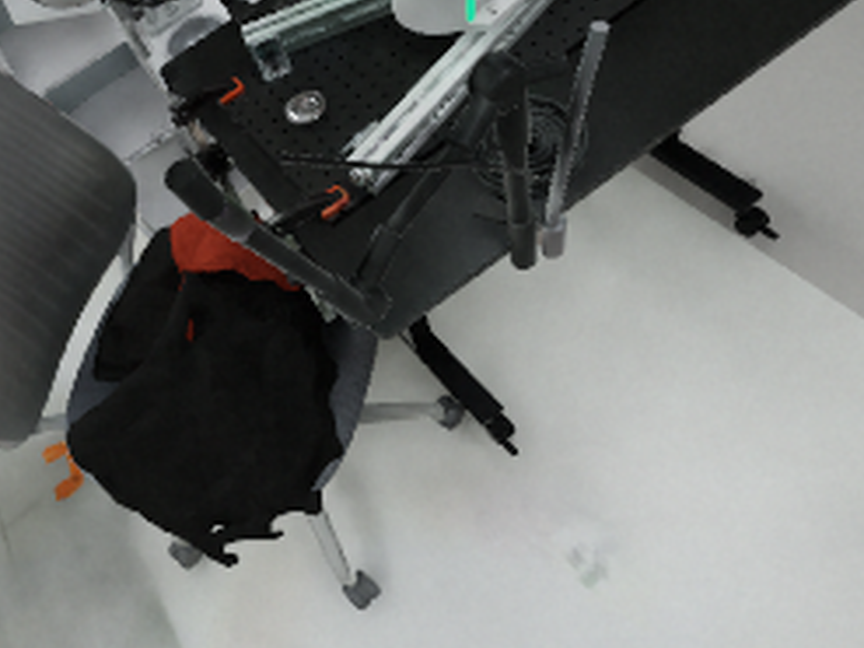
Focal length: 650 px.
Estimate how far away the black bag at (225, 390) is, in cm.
82.3
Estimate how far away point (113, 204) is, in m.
1.05
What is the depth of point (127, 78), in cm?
164.9
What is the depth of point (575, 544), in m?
1.27
